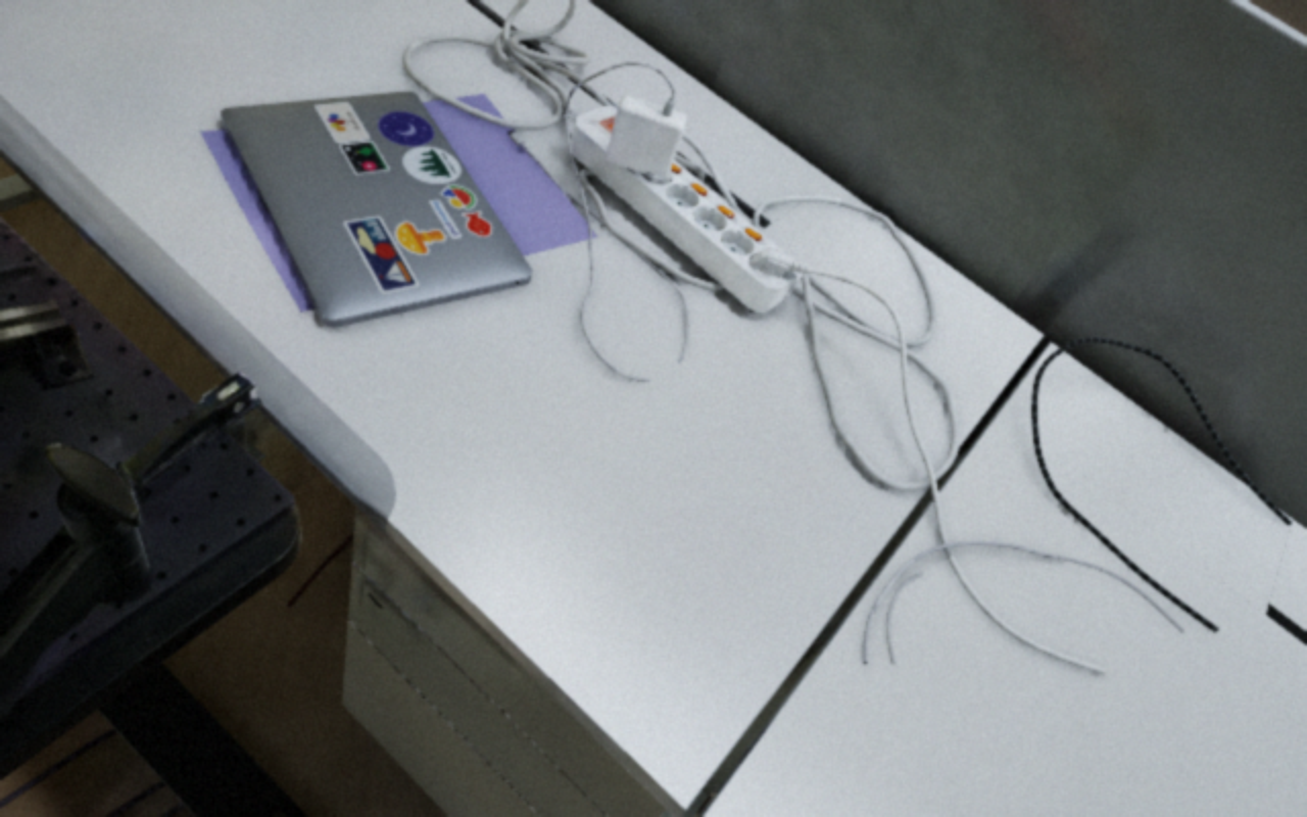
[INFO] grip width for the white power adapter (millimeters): 72
